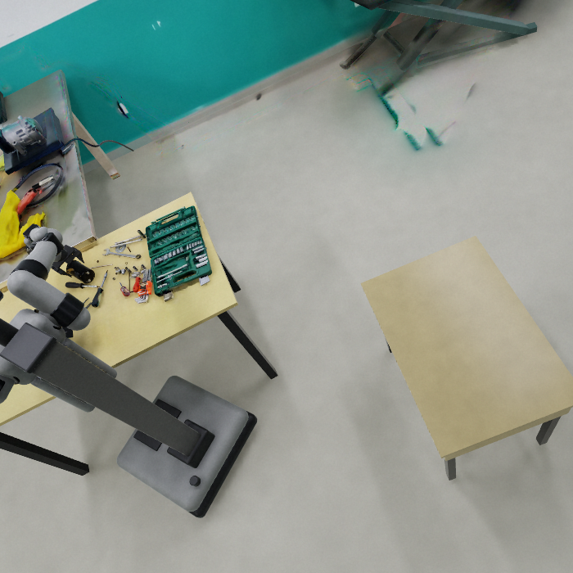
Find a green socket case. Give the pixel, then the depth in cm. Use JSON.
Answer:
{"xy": [185, 227], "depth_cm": 214.4}

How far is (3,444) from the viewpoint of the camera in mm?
2060

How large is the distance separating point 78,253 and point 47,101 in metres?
1.383

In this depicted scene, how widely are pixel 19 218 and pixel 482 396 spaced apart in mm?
2203

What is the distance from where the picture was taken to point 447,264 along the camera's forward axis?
187.5 cm

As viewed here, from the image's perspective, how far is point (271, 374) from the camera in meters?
2.440

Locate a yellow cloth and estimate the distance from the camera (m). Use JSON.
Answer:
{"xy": [6, 223], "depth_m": 2.398}

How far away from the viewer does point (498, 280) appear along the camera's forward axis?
1780mm

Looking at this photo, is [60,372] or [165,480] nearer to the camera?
[60,372]

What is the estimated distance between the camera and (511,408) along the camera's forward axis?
1542 millimetres

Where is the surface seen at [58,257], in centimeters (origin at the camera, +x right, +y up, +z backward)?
(-77.9, 9.9, -174.5)

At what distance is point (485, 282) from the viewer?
1790mm

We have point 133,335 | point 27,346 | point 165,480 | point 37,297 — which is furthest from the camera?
point 165,480

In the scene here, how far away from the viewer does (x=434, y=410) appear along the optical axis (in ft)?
5.273

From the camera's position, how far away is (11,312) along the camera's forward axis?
2202 mm

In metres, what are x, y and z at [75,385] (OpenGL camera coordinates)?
(-0.612, -0.290, -1.475)

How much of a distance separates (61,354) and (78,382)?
0.410 ft

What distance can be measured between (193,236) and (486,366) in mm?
1239

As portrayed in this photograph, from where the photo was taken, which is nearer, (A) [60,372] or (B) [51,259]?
(A) [60,372]
